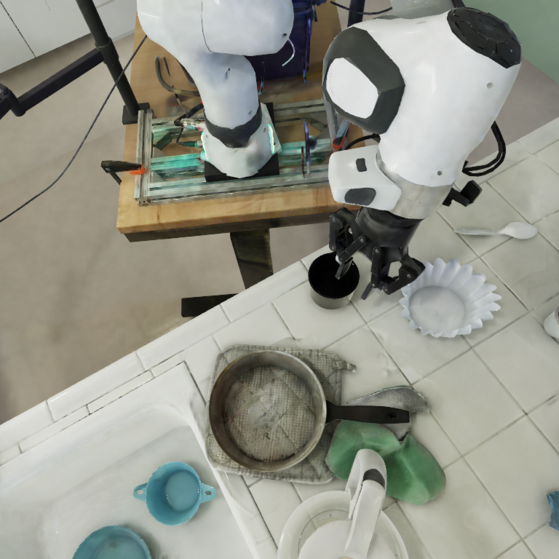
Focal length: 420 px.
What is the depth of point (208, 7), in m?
0.633
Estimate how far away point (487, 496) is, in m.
0.563
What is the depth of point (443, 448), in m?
0.591
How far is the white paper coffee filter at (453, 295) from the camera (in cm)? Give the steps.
True size ≈ 11.6 cm
Endpoints: (421, 333), (472, 273)
Size in pixels = √((472 − 421)² + (333 − 273)²) = 79 px
Distance from the camera = focal length × true size / size in pixels = 420 × 11.6 / 79 = 61.7 cm
